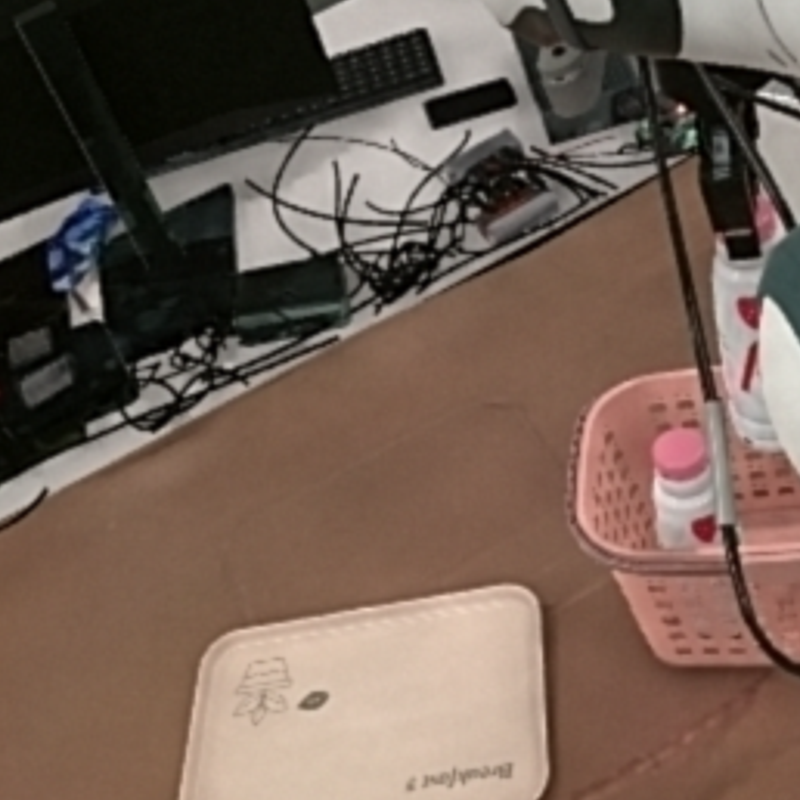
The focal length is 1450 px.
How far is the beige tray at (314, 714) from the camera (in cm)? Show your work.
Real span ≈ 30.6 cm
Edge pixels: (186, 746), (545, 695)
Apparent span = √((545 − 186)² + (746 − 695)²) = 363 px
Distance = focal length × real span / apparent span = 1450 × 30.6 / 363 = 122.2 cm
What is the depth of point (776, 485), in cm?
121.6
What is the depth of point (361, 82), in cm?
189.4
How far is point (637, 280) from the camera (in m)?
1.50
